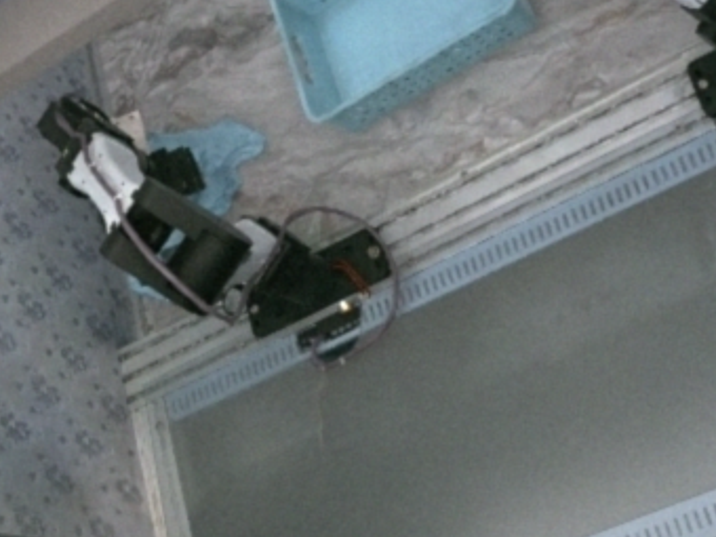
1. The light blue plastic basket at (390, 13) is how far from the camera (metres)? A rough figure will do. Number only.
1.9
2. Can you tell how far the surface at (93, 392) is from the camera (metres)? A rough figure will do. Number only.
1.9
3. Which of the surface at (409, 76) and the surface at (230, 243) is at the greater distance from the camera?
surface at (409, 76)
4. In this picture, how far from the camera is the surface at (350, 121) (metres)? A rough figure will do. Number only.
1.8
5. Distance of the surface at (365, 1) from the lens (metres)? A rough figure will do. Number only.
1.9
